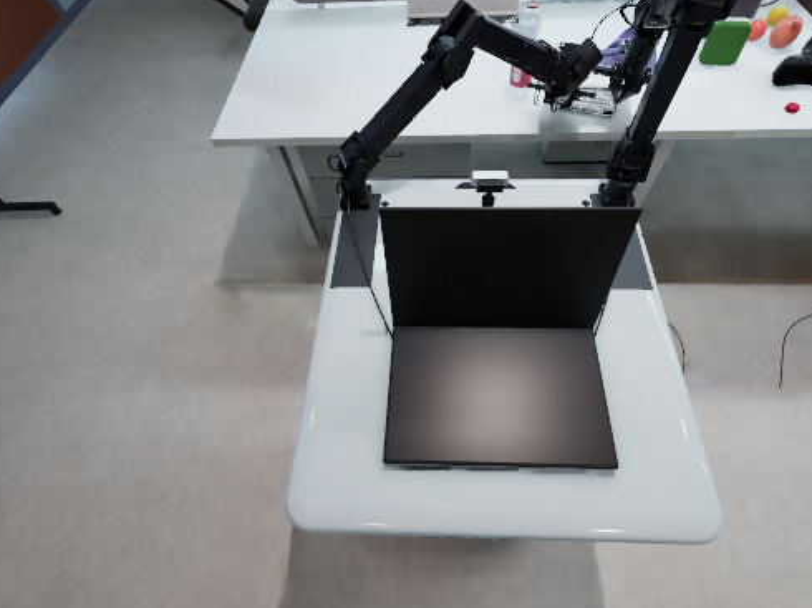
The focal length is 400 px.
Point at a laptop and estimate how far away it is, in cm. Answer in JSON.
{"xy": [484, 325], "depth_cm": 76.4}
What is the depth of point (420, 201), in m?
0.957
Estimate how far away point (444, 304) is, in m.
0.726
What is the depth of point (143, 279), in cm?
184.2
